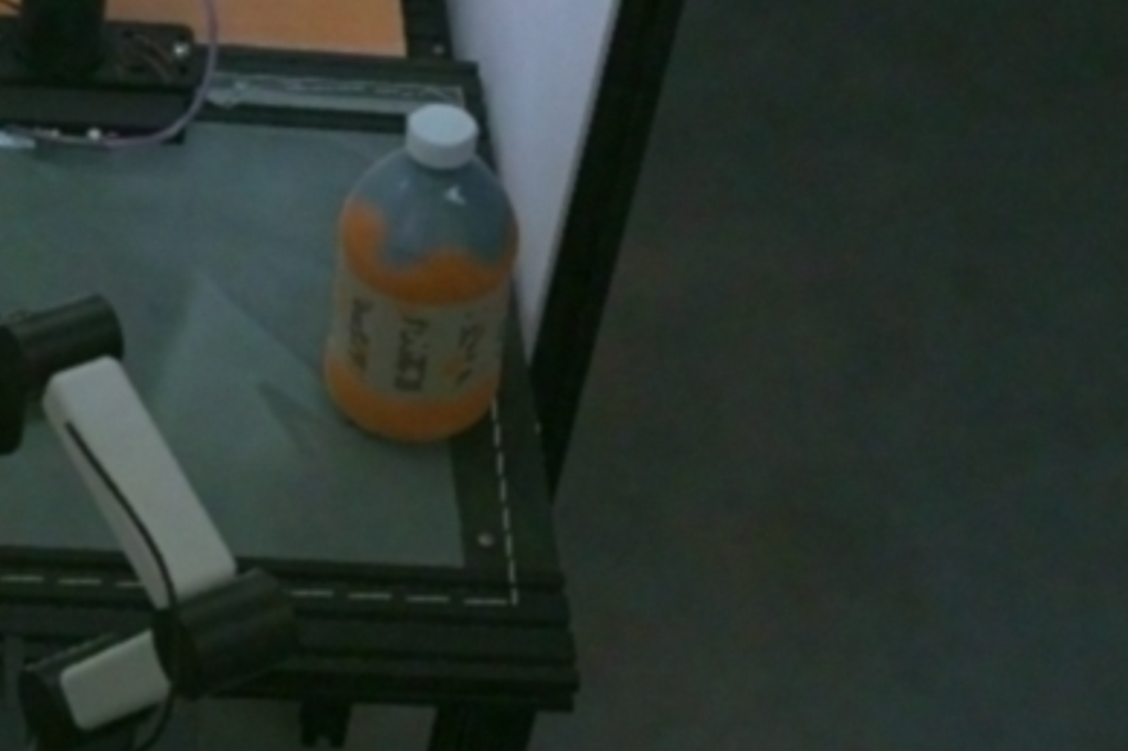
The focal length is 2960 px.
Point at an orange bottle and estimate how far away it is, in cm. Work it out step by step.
Location: (448, 358)
Edge pixels: (339, 263), (509, 281)
Size in pixels = √((509 − 339)² + (281 − 263)²) = 171 px
True size ≈ 10.7 cm
Depth = focal length × true size / size in pixels = 2960 × 10.7 / 171 = 185.2 cm
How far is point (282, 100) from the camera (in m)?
2.162
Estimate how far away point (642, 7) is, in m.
1.847
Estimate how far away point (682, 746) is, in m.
2.742
